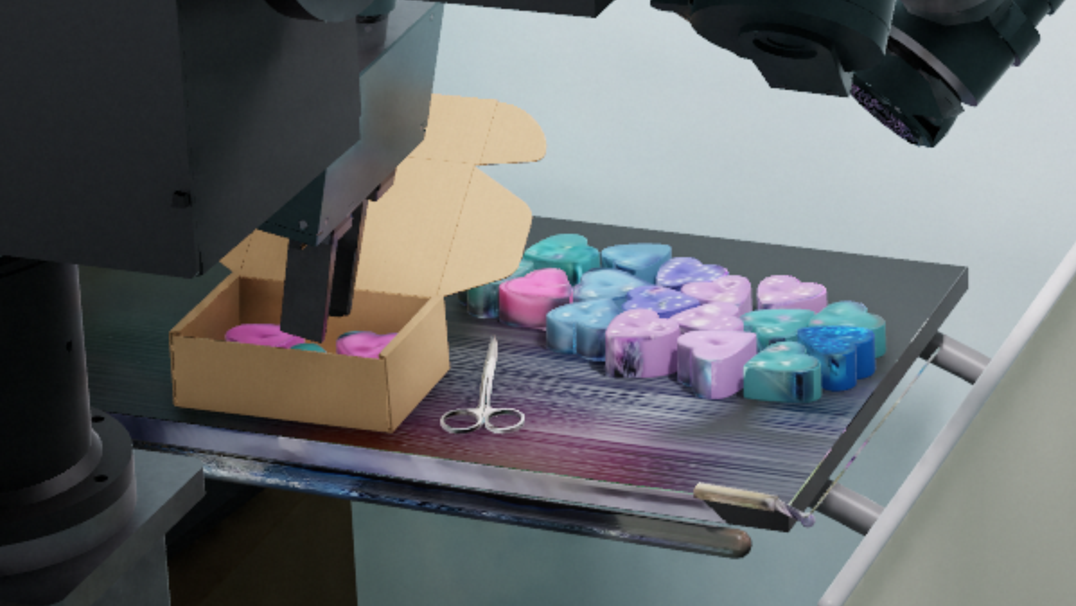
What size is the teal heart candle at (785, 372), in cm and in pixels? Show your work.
Physical size ≈ 4.1 cm
Edges: (743, 372), (820, 372)
Size in pixels = 820 − 743 = 77 px
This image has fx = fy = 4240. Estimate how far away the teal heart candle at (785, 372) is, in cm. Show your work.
Depth = focal length × physical size ÷ size in pixels = 4240 × 4.1 ÷ 77 = 225.8 cm
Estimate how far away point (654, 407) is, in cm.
226.5
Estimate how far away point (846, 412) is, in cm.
225.2
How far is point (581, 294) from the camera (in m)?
2.36
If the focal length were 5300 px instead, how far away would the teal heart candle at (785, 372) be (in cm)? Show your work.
Depth = focal length × physical size ÷ size in pixels = 5300 × 4.1 ÷ 77 = 282.2 cm
